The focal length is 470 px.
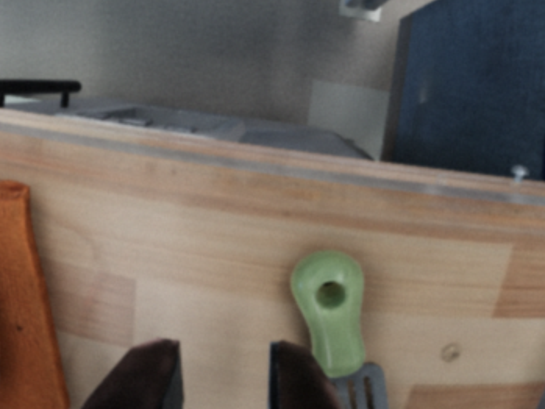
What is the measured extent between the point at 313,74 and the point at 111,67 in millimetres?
294

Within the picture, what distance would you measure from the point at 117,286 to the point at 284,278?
0.195 feet

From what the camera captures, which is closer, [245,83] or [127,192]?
[127,192]

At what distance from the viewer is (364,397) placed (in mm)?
167

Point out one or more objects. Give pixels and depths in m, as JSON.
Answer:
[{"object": "spatula", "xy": [334, 328], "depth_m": 0.144}]

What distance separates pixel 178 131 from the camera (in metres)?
0.272

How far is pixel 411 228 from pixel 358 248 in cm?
1.9

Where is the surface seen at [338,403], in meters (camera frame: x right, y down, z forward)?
(0.013, 0.039, 0.087)

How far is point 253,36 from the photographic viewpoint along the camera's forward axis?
62.6cm

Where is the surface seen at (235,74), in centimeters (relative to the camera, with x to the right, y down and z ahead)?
(-5.3, -18.2, 63.9)

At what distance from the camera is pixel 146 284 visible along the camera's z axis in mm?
162

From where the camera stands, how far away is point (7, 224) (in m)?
0.150

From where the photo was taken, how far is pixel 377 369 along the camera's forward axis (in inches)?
6.53

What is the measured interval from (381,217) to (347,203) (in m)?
0.013

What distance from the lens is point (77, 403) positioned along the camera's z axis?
17.7cm

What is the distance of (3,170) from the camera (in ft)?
0.501

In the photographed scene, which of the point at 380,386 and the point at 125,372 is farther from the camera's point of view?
the point at 380,386
